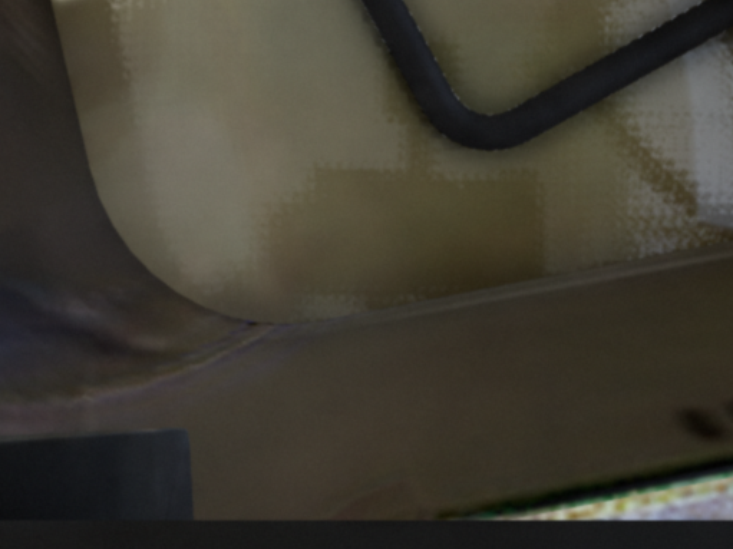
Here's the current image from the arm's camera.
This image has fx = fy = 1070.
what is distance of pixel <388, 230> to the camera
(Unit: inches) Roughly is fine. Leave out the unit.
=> 12
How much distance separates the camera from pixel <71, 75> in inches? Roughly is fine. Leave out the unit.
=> 12
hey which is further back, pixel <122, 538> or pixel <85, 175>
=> pixel <85, 175>
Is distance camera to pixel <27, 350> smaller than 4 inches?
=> no
